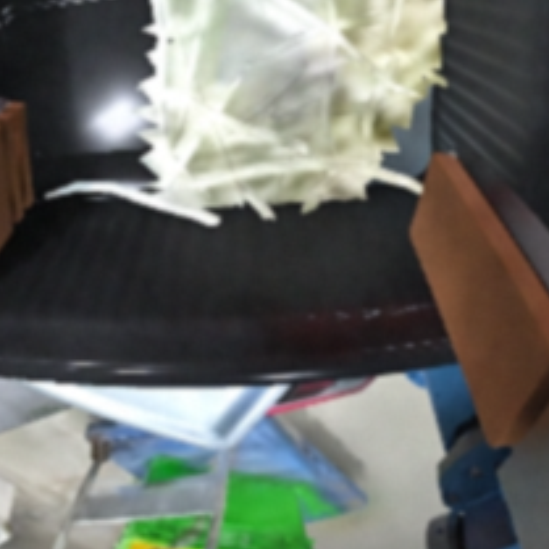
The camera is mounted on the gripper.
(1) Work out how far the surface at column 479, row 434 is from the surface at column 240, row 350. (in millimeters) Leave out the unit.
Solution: 299
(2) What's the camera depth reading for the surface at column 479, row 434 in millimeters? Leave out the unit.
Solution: 354
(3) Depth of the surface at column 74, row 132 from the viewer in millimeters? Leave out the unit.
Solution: 138
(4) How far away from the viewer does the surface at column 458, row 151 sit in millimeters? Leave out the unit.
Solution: 68
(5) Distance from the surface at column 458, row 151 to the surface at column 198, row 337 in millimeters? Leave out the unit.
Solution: 79
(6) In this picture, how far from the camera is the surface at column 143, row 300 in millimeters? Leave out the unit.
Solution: 130
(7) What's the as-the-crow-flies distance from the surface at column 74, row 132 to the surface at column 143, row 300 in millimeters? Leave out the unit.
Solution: 54
